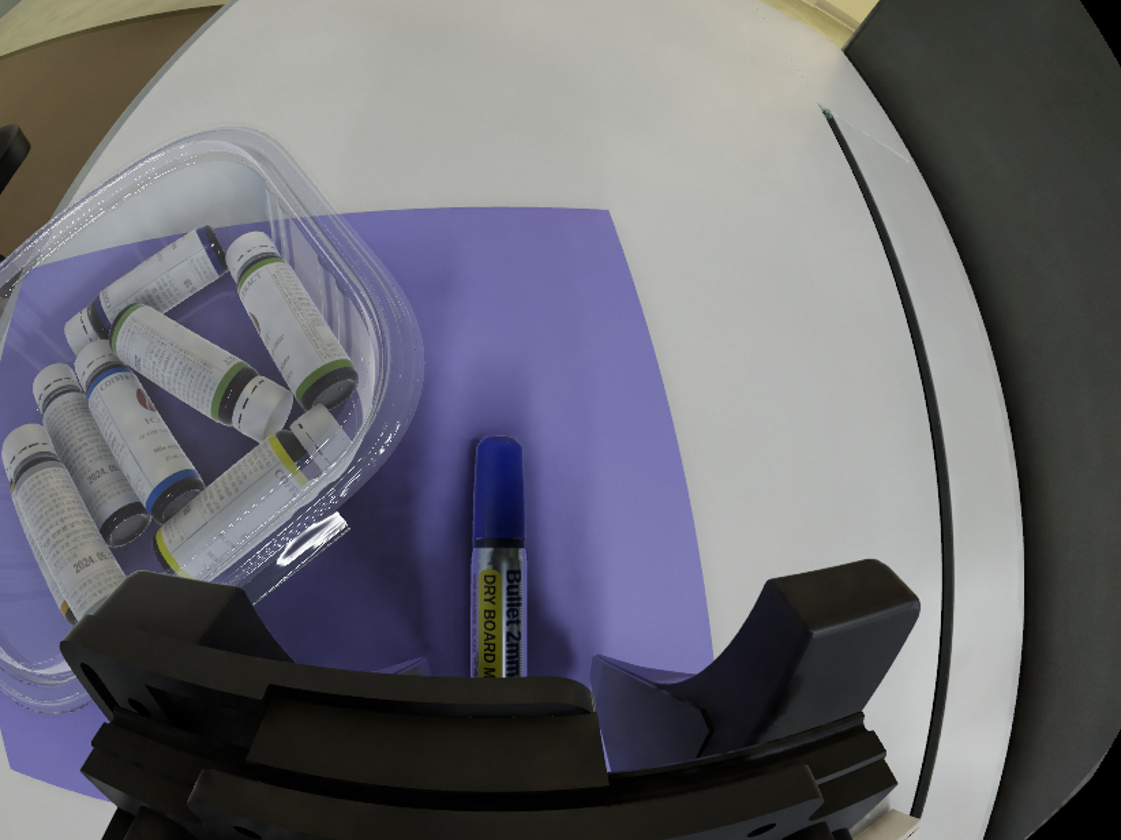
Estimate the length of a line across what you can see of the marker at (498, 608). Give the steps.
True span ≈ 1.8 cm
Endpoints: (470, 608), (526, 608)
Span in the image = 526 − 470 = 56 px
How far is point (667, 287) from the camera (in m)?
0.225
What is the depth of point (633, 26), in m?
0.330
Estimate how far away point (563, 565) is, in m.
0.171
